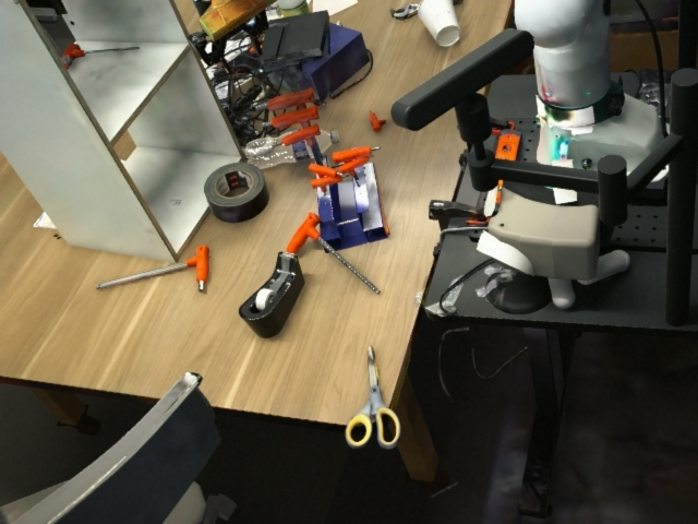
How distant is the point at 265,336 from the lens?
4.980 ft

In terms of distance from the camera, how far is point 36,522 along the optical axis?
1136mm

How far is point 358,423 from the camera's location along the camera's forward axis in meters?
1.348

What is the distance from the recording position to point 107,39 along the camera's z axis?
5.734 ft

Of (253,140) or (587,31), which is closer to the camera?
(587,31)

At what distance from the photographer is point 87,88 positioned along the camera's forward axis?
64.85 inches

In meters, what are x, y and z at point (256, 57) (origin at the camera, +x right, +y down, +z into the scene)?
(-0.230, -0.511, 2.124)

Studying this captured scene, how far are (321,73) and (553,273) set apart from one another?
35.68 inches

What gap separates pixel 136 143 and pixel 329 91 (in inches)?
18.45

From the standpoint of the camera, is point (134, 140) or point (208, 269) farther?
point (134, 140)

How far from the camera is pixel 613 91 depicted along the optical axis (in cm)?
130.1

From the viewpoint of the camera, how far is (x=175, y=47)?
1664 mm

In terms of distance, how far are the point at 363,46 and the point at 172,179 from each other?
542 mm

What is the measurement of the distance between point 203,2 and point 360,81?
2.195 ft

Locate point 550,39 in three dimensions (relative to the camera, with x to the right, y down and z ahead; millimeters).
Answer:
(267, -295, 1129)

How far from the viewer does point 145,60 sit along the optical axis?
166.0cm

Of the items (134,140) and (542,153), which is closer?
(542,153)
